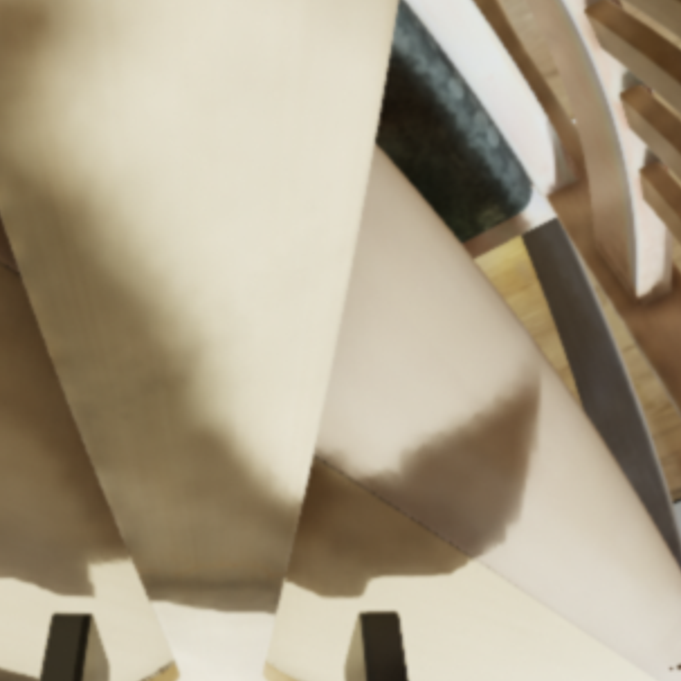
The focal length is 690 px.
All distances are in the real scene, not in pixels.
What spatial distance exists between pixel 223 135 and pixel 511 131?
16.84 inches

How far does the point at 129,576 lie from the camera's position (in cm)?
11.2

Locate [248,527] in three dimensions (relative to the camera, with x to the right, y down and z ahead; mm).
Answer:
(-11, 23, 81)

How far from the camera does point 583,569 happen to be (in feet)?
0.43

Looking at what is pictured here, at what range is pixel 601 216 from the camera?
0.39 meters

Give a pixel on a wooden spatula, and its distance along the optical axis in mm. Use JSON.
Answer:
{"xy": [129, 138], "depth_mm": 39}

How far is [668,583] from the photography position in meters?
0.17

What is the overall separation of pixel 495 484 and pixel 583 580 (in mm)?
53

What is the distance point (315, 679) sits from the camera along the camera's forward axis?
0.590 ft

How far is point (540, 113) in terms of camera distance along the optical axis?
0.42m

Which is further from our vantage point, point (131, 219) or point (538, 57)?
point (538, 57)

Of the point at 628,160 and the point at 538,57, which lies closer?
the point at 628,160

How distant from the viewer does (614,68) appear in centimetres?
27.0

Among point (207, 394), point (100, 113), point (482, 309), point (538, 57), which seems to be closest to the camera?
point (100, 113)

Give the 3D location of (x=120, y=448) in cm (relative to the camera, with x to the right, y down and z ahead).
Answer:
(-2.2, 1.0, 6.5)

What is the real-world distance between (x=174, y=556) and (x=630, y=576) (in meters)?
0.11

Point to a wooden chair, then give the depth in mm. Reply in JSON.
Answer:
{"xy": [482, 91], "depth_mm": 407}

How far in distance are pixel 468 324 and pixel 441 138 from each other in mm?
347

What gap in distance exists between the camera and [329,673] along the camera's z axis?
17.4 centimetres
